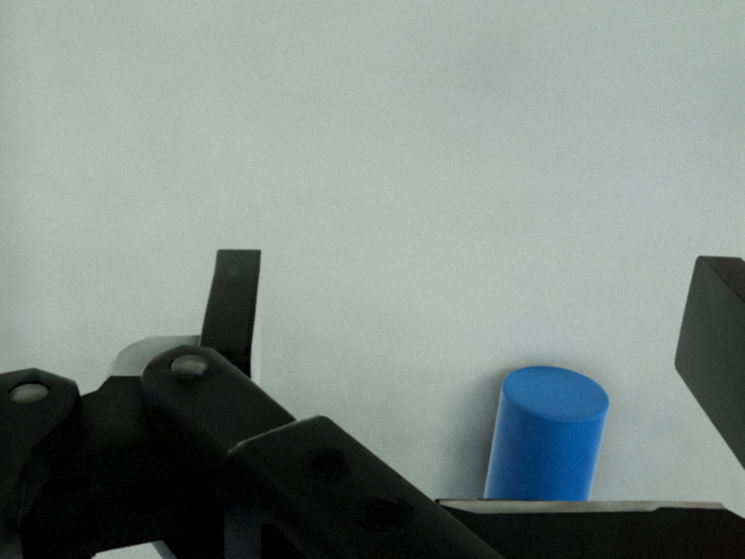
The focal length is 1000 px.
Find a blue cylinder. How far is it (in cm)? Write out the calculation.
Pixel: (567, 420)
Opposite edges: (494, 428), (600, 445)
Span in pixels = √((600 − 494)² + (445 − 428)²) = 107 px
Actual span ≈ 2.9 cm
Depth = focal length × actual span ÷ span in pixels = 1000 × 2.9 ÷ 107 = 27.1 cm
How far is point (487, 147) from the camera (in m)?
0.26
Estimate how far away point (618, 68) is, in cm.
25.5
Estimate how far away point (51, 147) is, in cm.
26.2
